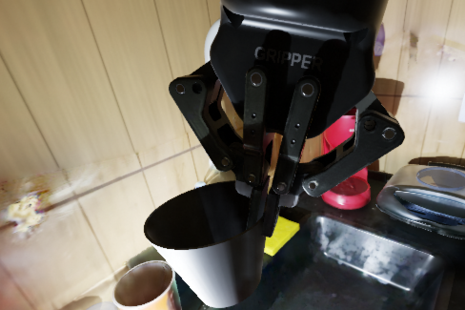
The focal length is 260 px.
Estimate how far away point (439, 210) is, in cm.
56.1
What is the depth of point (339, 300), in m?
0.583
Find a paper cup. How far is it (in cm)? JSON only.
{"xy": [150, 286], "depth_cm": 42.6}
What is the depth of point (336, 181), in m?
0.146
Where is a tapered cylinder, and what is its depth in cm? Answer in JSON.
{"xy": [230, 250], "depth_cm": 16.5}
